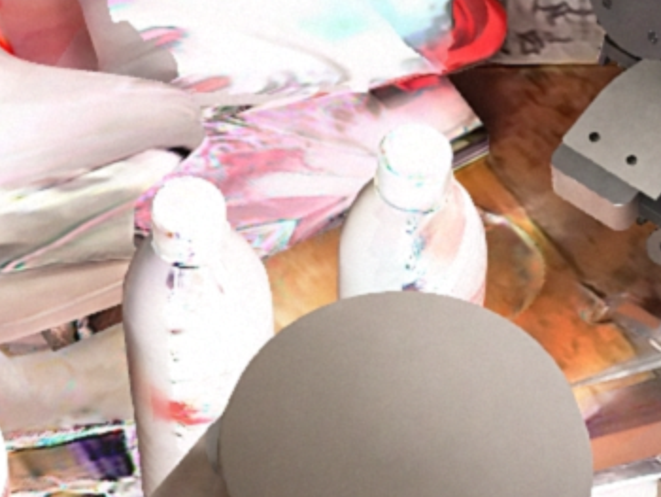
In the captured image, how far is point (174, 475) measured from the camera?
1.903m

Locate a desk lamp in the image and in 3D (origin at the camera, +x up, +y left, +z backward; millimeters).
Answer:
[384, 422], at (-62, -19, -1841)

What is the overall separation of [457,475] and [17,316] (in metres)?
0.454

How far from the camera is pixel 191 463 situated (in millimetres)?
1884

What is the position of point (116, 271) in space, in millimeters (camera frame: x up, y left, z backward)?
(-10, 93, -2235)

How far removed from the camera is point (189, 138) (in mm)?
2250

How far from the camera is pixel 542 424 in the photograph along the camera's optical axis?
1860mm

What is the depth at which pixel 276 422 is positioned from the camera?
1857 millimetres

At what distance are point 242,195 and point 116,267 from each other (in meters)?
0.120

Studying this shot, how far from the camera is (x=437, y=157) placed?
210.2cm

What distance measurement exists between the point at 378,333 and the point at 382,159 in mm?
240

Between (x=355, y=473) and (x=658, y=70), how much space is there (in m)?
0.464

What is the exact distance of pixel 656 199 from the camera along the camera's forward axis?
7.292 feet

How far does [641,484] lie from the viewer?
2.226m

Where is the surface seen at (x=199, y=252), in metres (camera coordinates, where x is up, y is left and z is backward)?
(-0.002, 0.053, -2.089)
